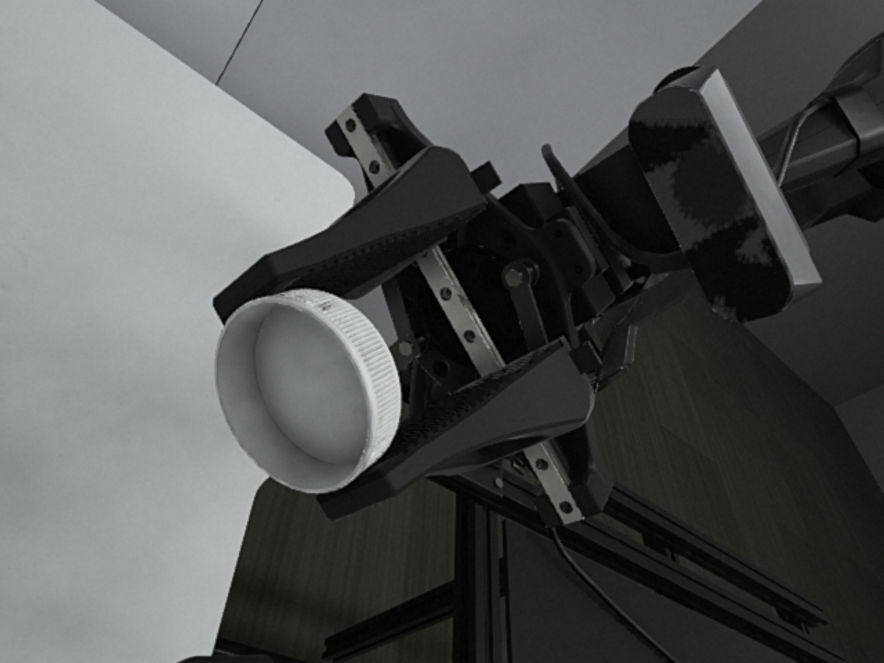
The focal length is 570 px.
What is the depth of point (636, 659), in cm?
58.2
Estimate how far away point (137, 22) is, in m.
0.615
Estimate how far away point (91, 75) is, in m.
0.521
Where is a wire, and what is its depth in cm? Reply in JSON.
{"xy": [578, 569], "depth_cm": 57.4}
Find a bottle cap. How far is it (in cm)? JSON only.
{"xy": [322, 395], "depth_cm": 12.0}
